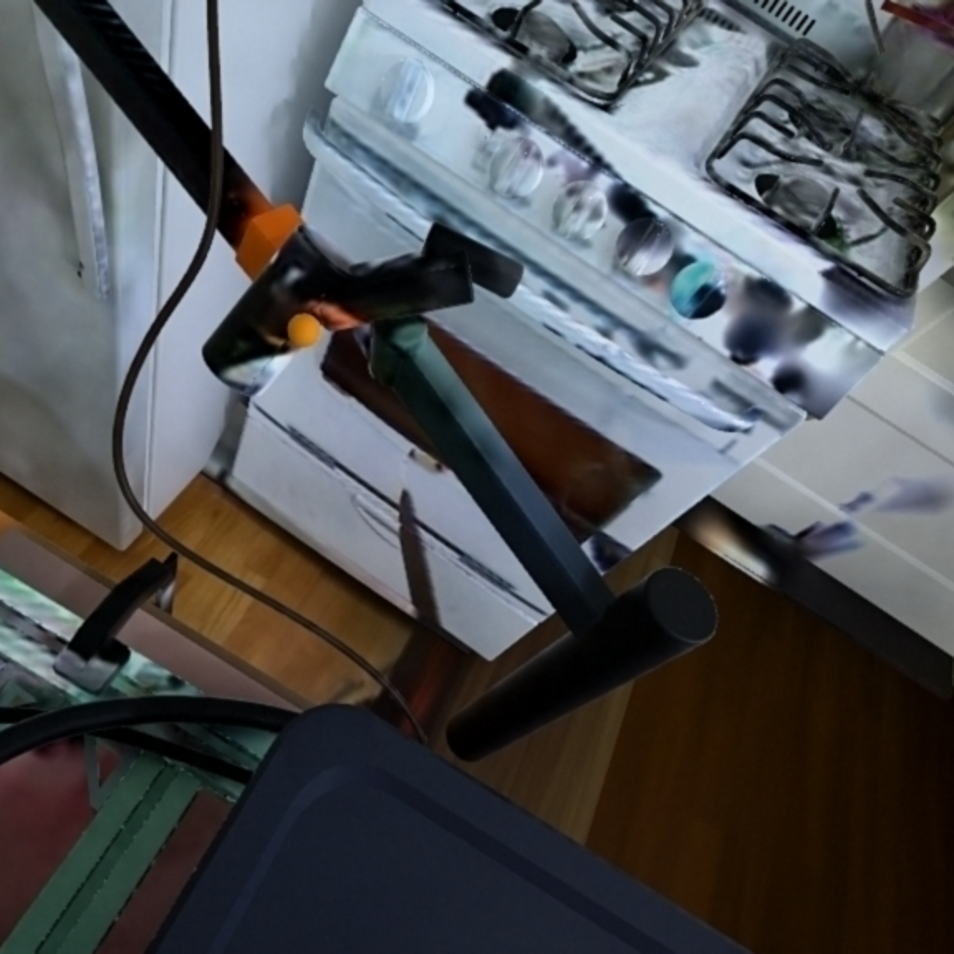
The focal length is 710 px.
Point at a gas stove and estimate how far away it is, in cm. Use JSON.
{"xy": [766, 80], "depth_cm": 85.5}
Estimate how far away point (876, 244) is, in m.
0.771
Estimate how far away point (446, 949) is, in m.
0.269
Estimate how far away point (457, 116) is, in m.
0.706
